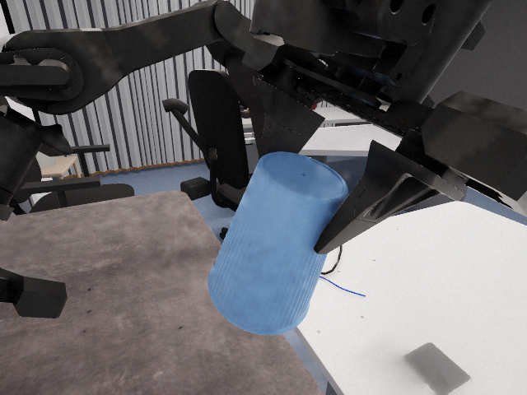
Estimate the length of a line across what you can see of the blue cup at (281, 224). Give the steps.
Physical size ≈ 12.7 cm
Edges: (245, 330), (305, 156)
Apparent size = sqrt((305 - 245)^2 + (330 - 156)^2) = 184 px
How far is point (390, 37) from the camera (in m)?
0.094
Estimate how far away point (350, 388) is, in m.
0.352
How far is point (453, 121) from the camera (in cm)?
10.4
